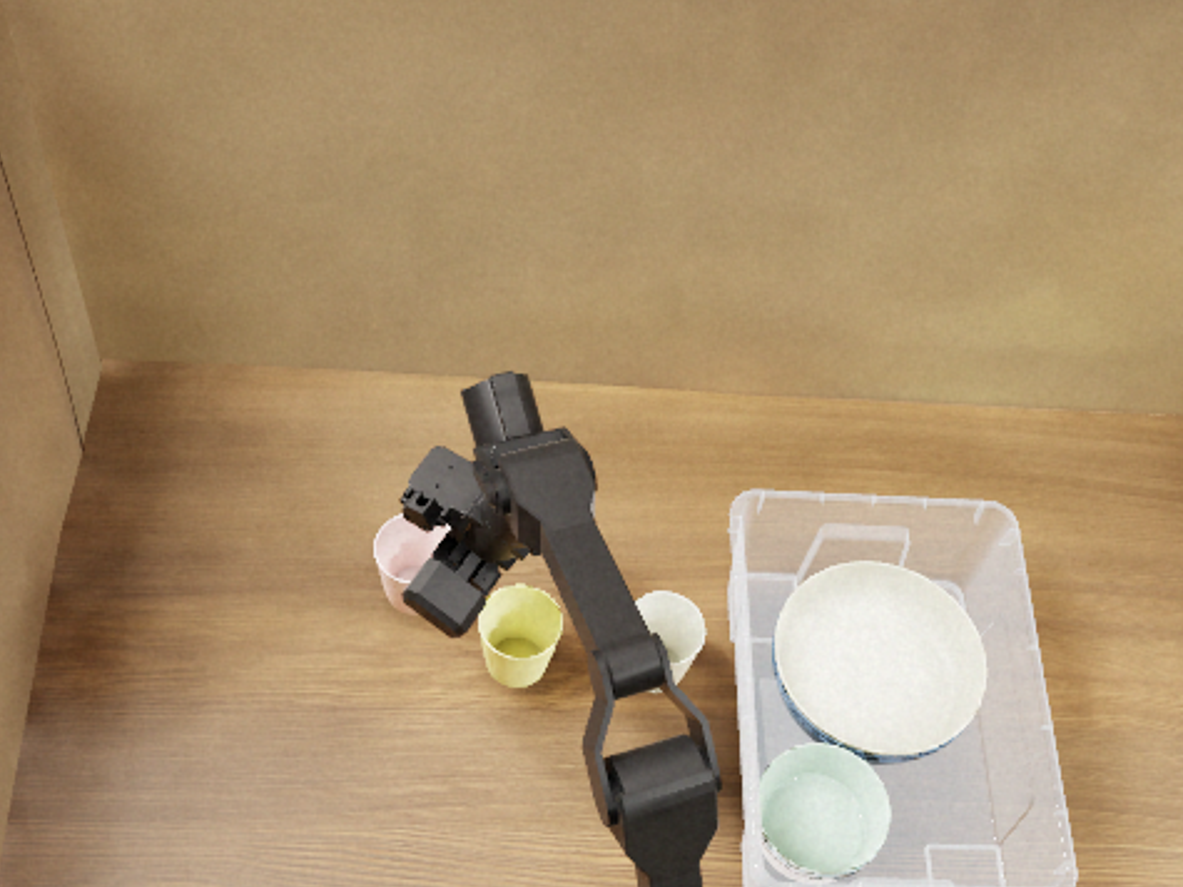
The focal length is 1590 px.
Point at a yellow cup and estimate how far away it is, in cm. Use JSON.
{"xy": [519, 661], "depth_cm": 143.6}
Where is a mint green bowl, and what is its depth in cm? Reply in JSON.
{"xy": [835, 803], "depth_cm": 144.8}
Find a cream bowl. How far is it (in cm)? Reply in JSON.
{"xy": [882, 664], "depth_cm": 153.4}
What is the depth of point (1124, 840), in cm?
149.5
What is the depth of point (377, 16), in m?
1.28
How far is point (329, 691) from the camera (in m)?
1.48
